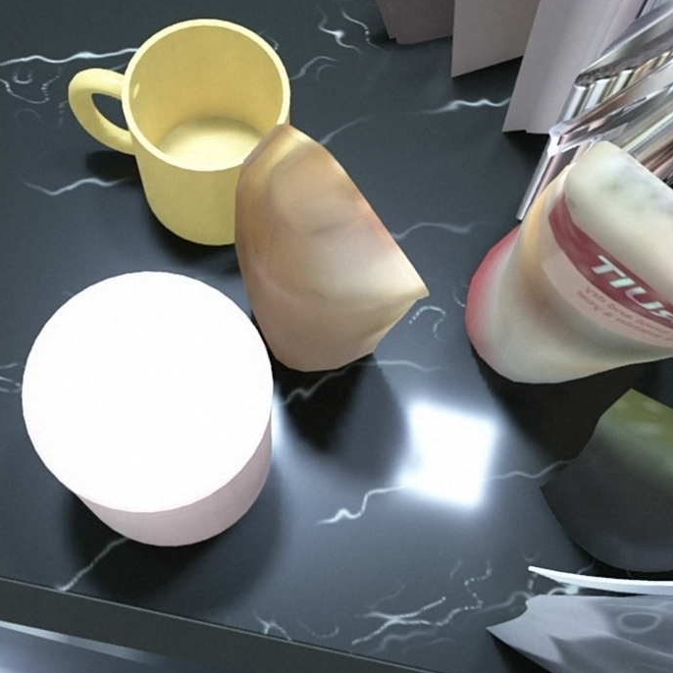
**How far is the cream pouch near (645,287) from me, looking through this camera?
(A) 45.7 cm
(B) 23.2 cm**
(A) 45.7 cm

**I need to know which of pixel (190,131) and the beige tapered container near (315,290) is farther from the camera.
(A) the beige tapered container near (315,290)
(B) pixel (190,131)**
(B) pixel (190,131)

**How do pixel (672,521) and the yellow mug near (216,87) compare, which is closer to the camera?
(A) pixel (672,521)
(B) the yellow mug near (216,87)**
(A) pixel (672,521)

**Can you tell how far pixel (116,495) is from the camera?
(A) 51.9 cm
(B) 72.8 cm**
(A) 51.9 cm

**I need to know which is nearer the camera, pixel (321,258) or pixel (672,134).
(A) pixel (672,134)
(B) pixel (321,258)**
(B) pixel (321,258)

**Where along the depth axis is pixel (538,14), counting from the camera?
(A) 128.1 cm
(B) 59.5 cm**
(B) 59.5 cm

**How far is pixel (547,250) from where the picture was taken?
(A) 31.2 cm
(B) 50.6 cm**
(B) 50.6 cm

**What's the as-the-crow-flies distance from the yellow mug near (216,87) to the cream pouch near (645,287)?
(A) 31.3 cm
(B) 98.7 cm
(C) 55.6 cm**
(A) 31.3 cm

